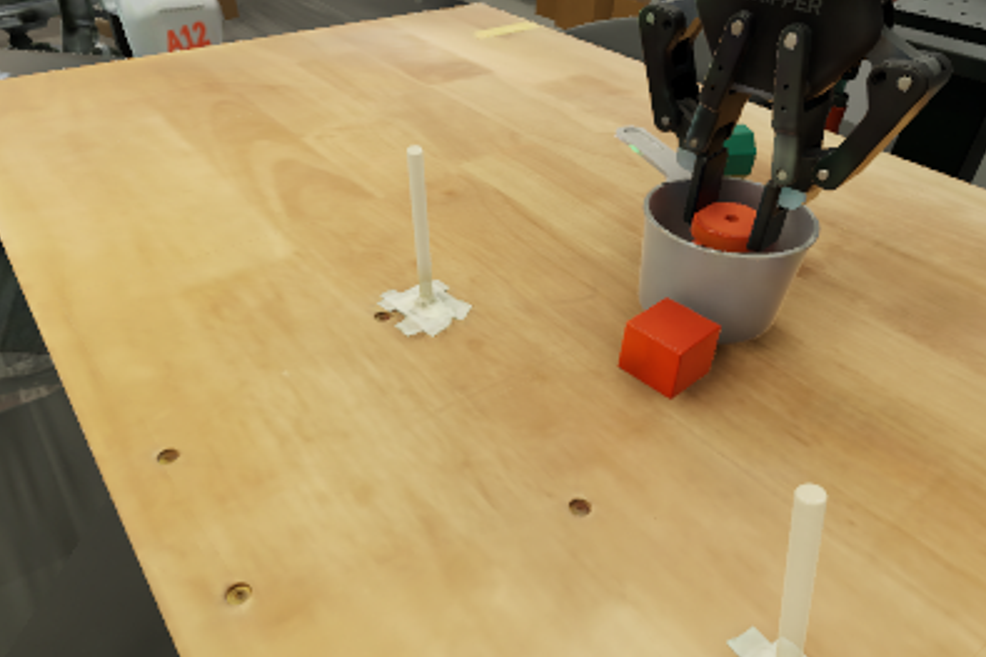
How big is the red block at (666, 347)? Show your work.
Real span ≈ 4.2 cm
Edge pixels: (647, 384), (688, 308)
Span in pixels = √((688 - 647)² + (384 - 308)²) = 86 px
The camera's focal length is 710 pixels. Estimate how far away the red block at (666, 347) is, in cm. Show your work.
Depth = focal length · real span / span in pixels = 710 · 4.2 / 86 = 34.7 cm
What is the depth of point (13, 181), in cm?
49.8
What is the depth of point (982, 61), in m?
0.592
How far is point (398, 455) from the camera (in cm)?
30.9
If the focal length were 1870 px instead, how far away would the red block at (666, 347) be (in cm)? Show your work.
Depth = focal length · real span / span in pixels = 1870 · 4.2 / 86 = 91.3 cm
